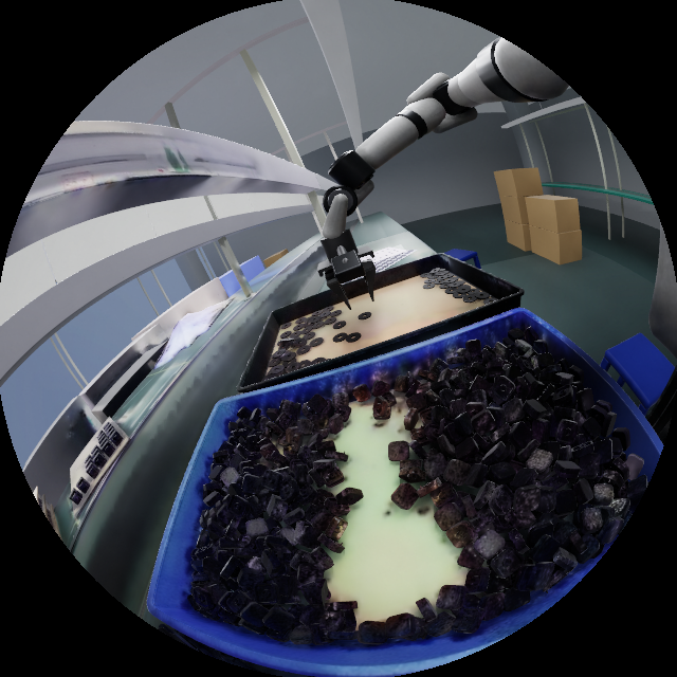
Estimate how far the spot at 458,252 lies from the spot at 347,159 in the physical scene. 155.7 cm
Estimate how far the spot at 533,436 lies from the spot at 289,331 in the physical scene. 50.5 cm
Estimate how far the spot at 229,417 lies from the spot at 563,311 in the physical scene. 198.2 cm
how far away is the spot at 458,252 from the camera in this shot 153.0 cm
What distance separates the spot at 229,417 from the camera? 31.1 cm
Can you tell how far the spot at 533,436 is from the camera? 14.2 cm
Is the spot at 347,159 more than 10 cm from where the picture was taken? Yes
